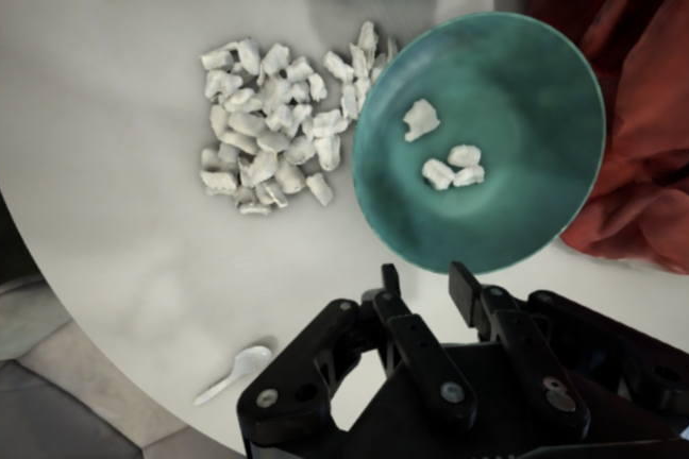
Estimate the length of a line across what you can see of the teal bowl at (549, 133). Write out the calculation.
True size ≈ 17.2 cm
Opposite edges: (393, 58), (564, 229)
Size in the image = √((564 − 393)² + (229 − 58)²) = 242 px
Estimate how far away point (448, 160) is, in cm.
25.0
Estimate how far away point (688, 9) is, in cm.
16.6
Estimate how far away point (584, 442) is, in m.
0.064
